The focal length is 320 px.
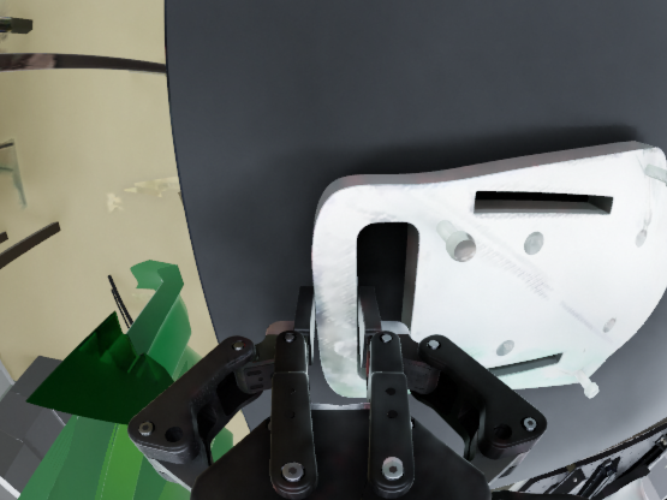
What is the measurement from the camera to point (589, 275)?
0.15 meters

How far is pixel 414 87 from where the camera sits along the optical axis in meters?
0.14

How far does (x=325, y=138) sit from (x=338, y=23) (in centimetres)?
5.8

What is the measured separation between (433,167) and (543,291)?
0.308 ft

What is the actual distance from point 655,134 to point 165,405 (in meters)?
0.32

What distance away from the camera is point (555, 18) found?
0.12m

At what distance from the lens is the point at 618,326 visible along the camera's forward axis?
17.3 cm

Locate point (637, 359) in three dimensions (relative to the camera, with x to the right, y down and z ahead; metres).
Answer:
(0.331, 0.117, 0.225)

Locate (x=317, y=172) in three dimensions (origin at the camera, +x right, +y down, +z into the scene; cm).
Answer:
(-0.8, -3.8, 15.6)

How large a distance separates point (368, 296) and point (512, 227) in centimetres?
7.8

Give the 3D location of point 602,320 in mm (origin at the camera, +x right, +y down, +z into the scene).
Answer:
(190, 48, 169)

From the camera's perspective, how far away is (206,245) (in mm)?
172

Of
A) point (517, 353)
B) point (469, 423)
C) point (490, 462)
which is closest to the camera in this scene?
point (490, 462)

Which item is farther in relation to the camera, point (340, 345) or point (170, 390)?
point (340, 345)

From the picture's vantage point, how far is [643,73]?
12.0cm

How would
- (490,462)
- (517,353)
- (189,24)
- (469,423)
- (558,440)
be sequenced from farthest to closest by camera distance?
(558,440)
(517,353)
(189,24)
(469,423)
(490,462)

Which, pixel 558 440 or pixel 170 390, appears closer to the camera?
pixel 170 390

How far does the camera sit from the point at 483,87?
5.38 inches

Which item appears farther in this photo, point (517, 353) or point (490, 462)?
point (517, 353)

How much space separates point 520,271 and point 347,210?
0.10m

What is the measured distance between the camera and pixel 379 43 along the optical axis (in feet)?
0.43

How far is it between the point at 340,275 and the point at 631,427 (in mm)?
554

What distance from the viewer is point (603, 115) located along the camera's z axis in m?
0.14
